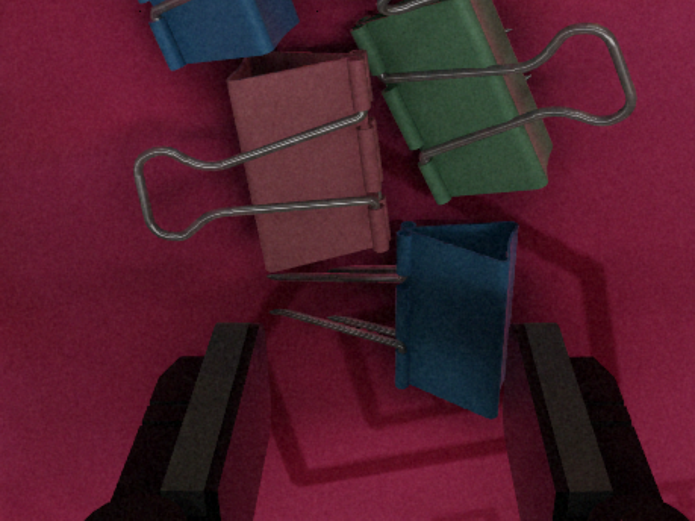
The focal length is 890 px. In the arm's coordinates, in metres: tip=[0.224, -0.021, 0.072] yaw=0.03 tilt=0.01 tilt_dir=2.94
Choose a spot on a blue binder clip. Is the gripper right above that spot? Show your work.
Blue binder clip: pixel (458, 265)
Spot straight below the gripper: (388, 292)
Error right in the image ≈ 0.011 m
Error up in the image ≈ 0.012 m
Image right, in the arm's axes = (cos(yaw), sin(yaw)) = (cos(0.03), sin(0.03)) = (1.000, 0.030)
Image up, in the arm's axes = (-sin(yaw), cos(yaw)) = (-0.030, 1.000)
Move = error right × image right + error up × image up = 0.011 × (1.000, 0.030) + 0.012 × (-0.030, 1.000) = (0.011, 0.012) m
New position = tip + move = (0.224, -0.021) + (0.011, 0.012) = (0.235, -0.009) m
Distance to move = √(0.011² + 0.012²) = 0.016 m
Lined up (within 0.02 m)? 0.016 < 0.02, so yes
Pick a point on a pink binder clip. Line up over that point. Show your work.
Pink binder clip: pixel (314, 126)
Spot straight below the gripper: (388, 292)
Error right in the image ≈ -0.011 m
Error up in the image ≈ 0.037 m
Image right, in the arm's axes = (cos(yaw), sin(yaw)) = (cos(0.03), sin(0.03)) = (1.000, 0.030)
Image up, in the arm's axes = (-sin(yaw), cos(yaw)) = (-0.030, 1.000)
Move = error right × image right + error up × image up = -0.011 × (1.000, 0.030) + 0.037 × (-0.030, 1.000) = (-0.012, 0.037) m
New position = tip + move = (0.224, -0.021) + (-0.012, 0.037) = (0.212, 0.016) m
Distance to move = √((-0.012)² + 0.037²) = 0.039 m
Lined up before moving (within 0.02 m)? 0.039 ≥ 0.02, so no
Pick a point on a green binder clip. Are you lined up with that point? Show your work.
Green binder clip: pixel (432, 58)
Spot straight below the gripper: (388, 292)
Error right in the image ≈ 0.006 m
Error up in the image ≈ 0.047 m
Image right, in the arm's axes = (cos(yaw), sin(yaw)) = (cos(0.03), sin(0.03)) = (1.000, 0.030)
Image up, in the arm's axes = (-sin(yaw), cos(yaw)) = (-0.030, 1.000)
Move = error right × image right + error up × image up = 0.006 × (1.000, 0.030) + 0.047 × (-0.030, 1.000) = (0.005, 0.047) m
New position = tip + move = (0.224, -0.021) + (0.005, 0.047) = (0.229, 0.026) m
Distance to move = √(0.005² + 0.047²) = 0.047 m
Lined up (within 0.02 m)? 0.047 ≥ 0.02, so no
